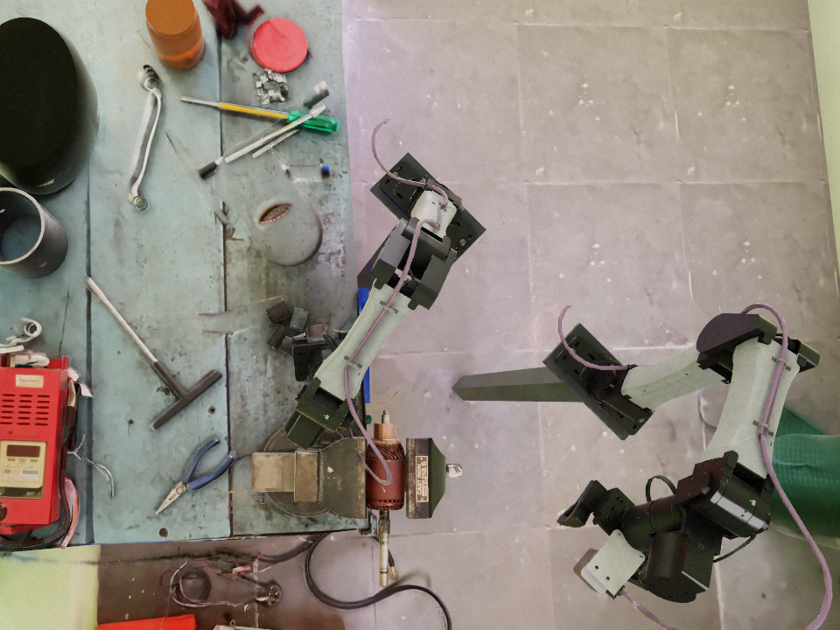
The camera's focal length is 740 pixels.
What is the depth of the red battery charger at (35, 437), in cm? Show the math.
Real span ~ 28.4 cm
Edge pixels: (31, 524), (39, 355)
Apparent span = sqrt((39 - 31)**2 + (524 - 355)**2) = 169 px
Depth = focal length * real span / apparent span = 740 * 28.4 / 169 = 124.4 cm
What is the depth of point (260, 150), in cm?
139.5
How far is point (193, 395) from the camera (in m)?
1.327
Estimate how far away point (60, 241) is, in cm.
130.2
